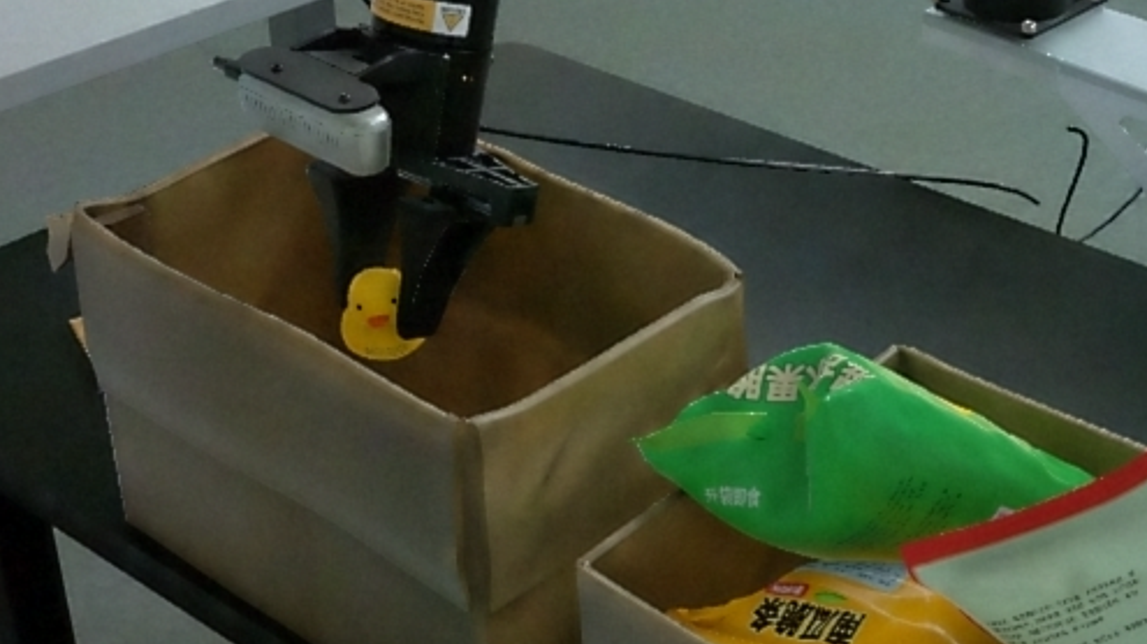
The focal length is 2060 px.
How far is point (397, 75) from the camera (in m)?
0.909
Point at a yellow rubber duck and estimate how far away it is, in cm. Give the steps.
Pixel: (381, 341)
Edge pixels: (360, 273), (390, 358)
Span in the image = √((390 − 360)² + (358 − 273)²) = 90 px
Physical span ≈ 4.4 cm
Depth = focal length × physical span ÷ span in the image = 2060 × 4.4 ÷ 90 = 100.7 cm
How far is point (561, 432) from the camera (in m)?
0.848
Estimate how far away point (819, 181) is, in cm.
138.8
